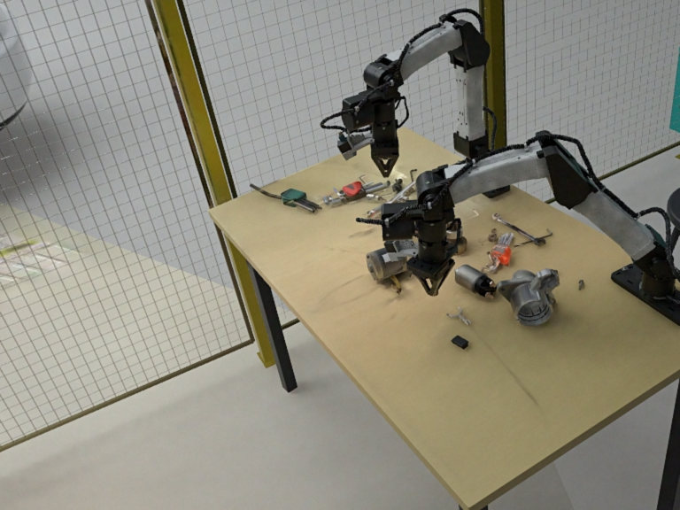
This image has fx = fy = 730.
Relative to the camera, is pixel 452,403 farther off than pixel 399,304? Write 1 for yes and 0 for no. 0
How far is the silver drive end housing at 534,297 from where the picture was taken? 1.47m
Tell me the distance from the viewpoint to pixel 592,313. 1.52m
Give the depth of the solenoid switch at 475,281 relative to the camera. 1.59m
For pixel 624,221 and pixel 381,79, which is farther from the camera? Pixel 381,79
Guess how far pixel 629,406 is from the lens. 1.33m
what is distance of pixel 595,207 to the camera 1.37m
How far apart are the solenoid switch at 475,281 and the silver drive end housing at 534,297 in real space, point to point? 0.16m
